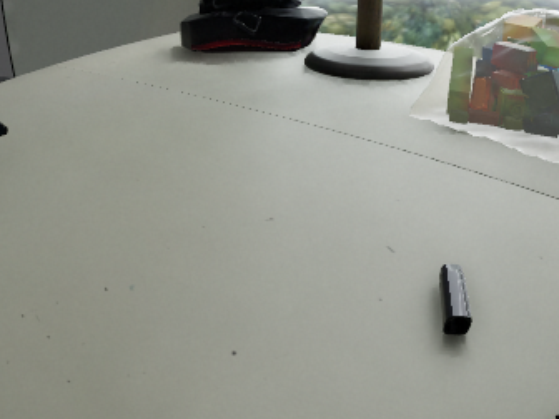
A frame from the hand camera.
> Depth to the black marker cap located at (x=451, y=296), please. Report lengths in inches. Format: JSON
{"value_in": 6.3}
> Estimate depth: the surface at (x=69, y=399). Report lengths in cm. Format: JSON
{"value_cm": 13.6}
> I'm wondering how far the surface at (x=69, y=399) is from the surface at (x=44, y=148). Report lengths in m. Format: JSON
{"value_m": 0.270}
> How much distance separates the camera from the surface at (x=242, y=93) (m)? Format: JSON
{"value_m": 0.434}
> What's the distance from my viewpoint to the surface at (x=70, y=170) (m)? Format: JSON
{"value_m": 0.299}
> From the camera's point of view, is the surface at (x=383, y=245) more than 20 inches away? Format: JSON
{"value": false}
